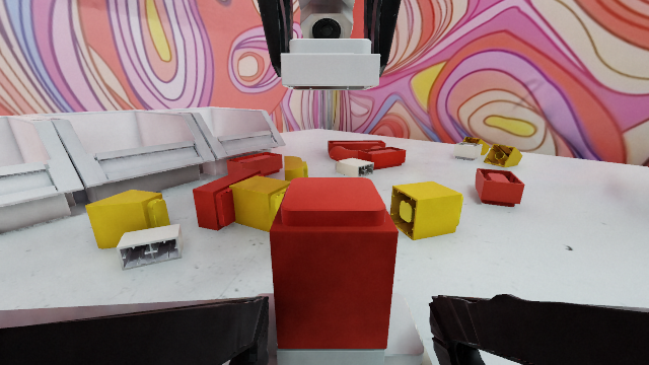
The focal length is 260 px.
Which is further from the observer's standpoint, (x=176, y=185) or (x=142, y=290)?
(x=176, y=185)

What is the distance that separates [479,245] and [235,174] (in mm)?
200

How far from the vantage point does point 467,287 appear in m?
0.143

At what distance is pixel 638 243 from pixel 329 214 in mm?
252

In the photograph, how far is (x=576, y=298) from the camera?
13.5cm

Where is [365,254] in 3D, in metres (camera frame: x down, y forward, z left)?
(0.018, 0.066, -0.010)

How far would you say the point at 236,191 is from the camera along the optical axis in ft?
0.667

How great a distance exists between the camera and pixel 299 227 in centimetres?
6.6

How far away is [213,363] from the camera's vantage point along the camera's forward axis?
39 mm

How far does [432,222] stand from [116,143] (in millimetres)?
416

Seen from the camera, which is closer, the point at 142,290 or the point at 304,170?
the point at 142,290

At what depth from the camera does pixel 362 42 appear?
0.276ft

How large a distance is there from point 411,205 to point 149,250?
17.5 cm

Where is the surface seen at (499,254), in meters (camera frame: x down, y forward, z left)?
(0.047, 0.172, -0.114)

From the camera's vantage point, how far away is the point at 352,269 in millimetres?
67

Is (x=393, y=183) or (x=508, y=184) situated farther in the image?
(x=393, y=183)

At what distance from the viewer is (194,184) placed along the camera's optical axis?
0.310m
